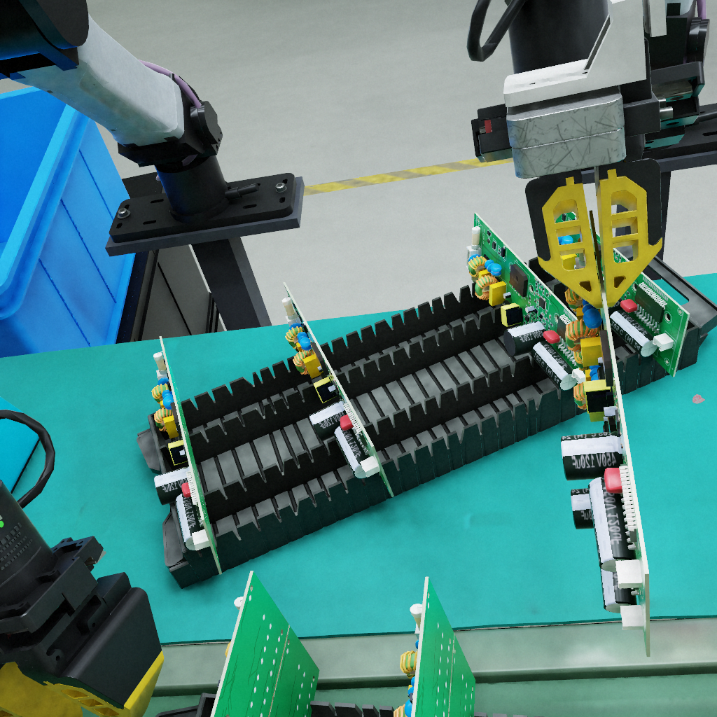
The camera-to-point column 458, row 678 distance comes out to 0.407 meters.
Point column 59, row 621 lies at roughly 0.375 meters from the camera.
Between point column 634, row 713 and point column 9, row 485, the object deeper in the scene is point column 9, row 485.
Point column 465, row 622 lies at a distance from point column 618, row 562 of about 0.184 meters.
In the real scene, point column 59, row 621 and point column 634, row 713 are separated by 0.313 meters, point to point.
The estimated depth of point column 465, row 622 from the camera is 0.491 meters.
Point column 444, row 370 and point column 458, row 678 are 0.277 meters apart.
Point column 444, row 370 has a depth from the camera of 0.636 meters.
